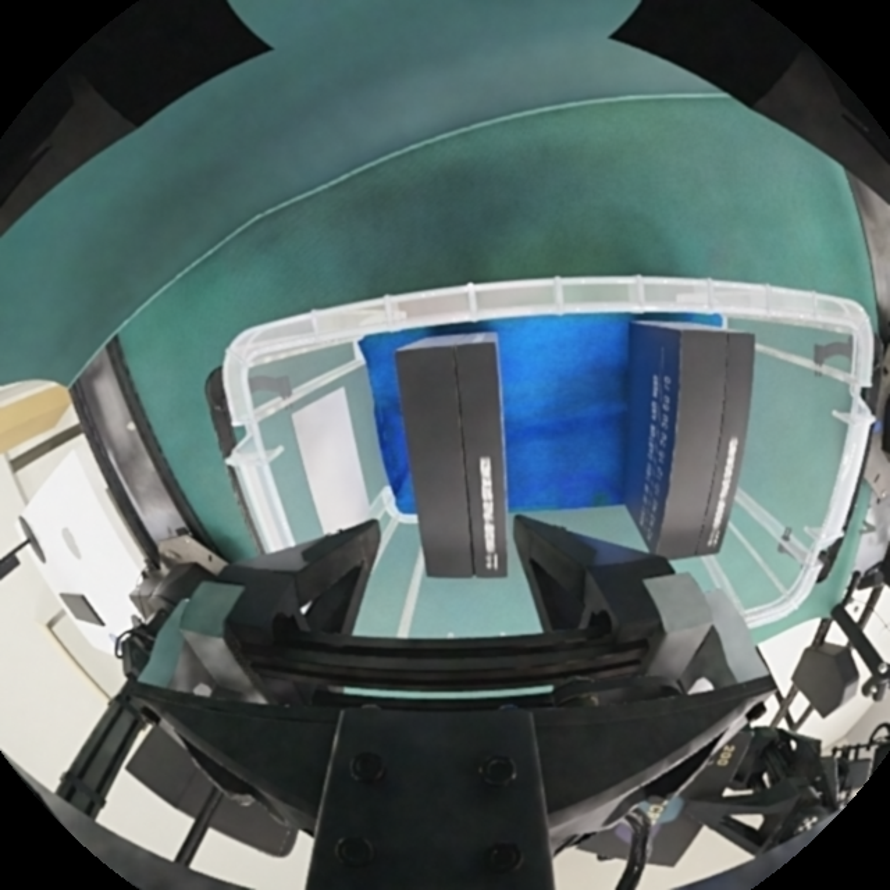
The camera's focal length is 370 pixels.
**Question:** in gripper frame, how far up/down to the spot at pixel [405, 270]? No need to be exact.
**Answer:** 5 in up

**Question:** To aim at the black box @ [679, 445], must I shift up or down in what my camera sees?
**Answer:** Up

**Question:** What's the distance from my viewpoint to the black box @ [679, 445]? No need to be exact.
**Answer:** 7 in

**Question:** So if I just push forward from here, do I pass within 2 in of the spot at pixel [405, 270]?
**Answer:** No

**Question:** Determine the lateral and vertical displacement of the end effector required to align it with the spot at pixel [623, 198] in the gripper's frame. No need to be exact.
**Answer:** 5 in to the right / 7 in up

